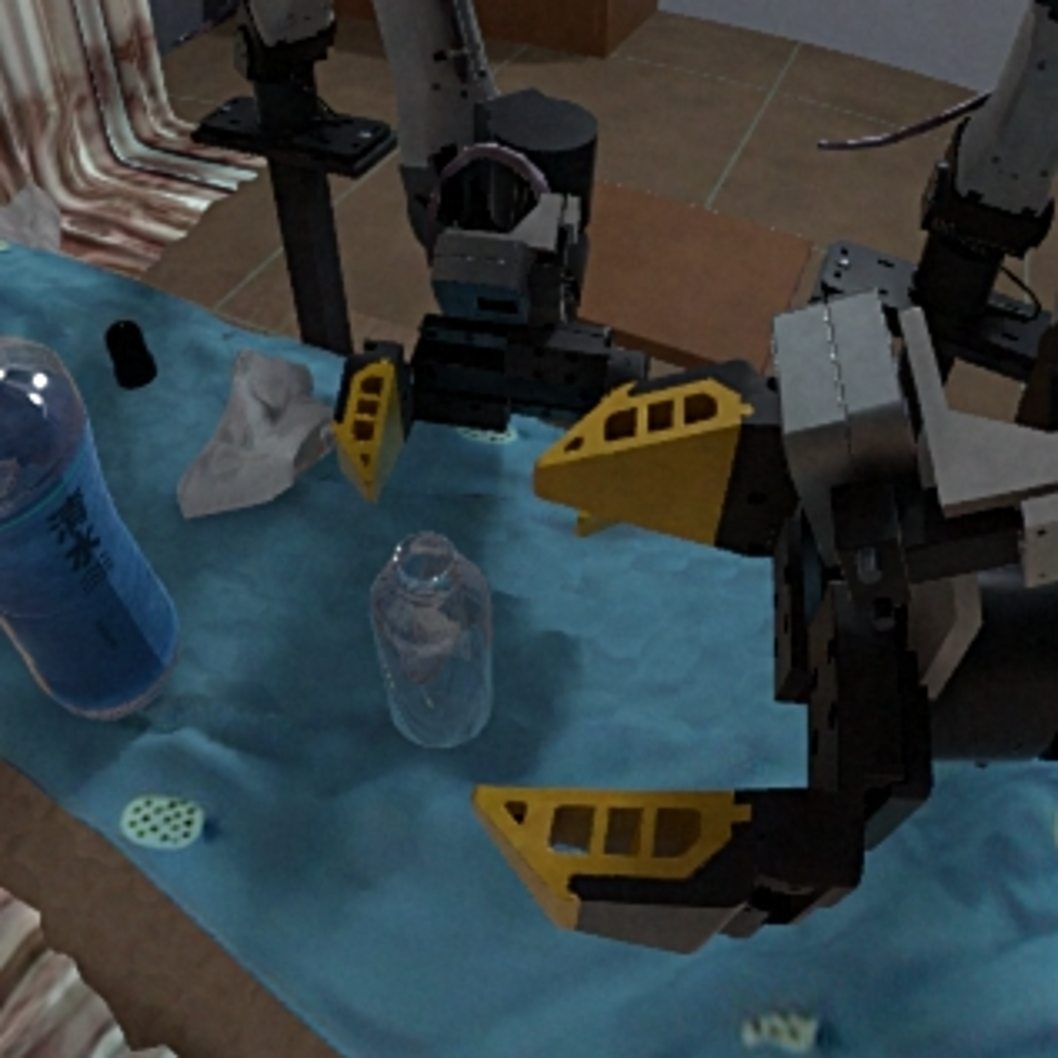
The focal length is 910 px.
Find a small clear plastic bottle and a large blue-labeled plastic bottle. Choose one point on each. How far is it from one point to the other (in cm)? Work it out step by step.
Small clear plastic bottle: at (455, 645), depth ≈ 36.1 cm
Large blue-labeled plastic bottle: at (41, 518), depth ≈ 33.4 cm
Difference across the image ≈ 17.1 cm
Depth difference = 36.1 - 33.4 = 2.7 cm
Straight-line distance = √(difference across the image² + depth difference²) = √(17.1² + 2.7²) = 17.3 cm
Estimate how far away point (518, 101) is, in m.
0.47
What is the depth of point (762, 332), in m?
0.92
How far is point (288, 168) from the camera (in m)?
0.88
